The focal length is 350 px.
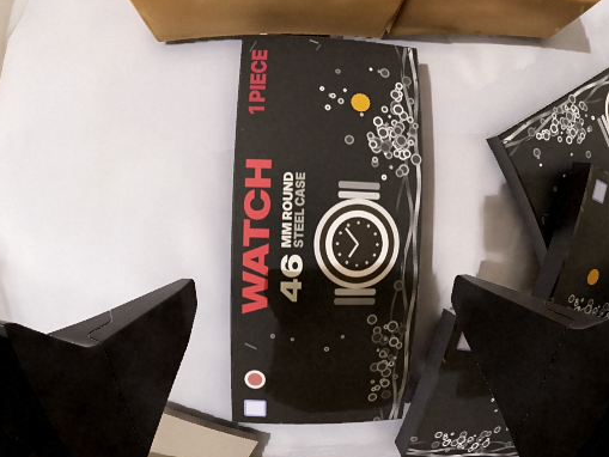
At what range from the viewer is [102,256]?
152 mm

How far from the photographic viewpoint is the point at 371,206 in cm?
14.5

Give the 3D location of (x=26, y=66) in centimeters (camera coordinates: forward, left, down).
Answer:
(14.7, 16.9, -10.0)

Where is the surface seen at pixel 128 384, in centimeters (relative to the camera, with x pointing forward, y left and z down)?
(6.4, 3.8, 3.4)

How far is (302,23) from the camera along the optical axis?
14.7 centimetres

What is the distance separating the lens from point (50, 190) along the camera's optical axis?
0.489 feet

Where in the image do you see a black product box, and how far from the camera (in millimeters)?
[298,294], 143 millimeters

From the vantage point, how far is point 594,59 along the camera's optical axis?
16.8 centimetres

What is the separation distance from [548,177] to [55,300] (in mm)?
263

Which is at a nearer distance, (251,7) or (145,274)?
(251,7)

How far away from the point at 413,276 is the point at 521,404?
8.1 cm

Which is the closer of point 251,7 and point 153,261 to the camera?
point 251,7

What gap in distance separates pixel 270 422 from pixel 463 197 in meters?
0.146

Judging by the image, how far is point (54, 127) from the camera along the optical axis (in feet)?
0.496

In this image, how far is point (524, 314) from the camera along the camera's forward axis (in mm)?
73

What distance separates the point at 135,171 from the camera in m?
0.156

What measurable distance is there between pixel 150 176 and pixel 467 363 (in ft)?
0.597

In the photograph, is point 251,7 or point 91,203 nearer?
point 251,7
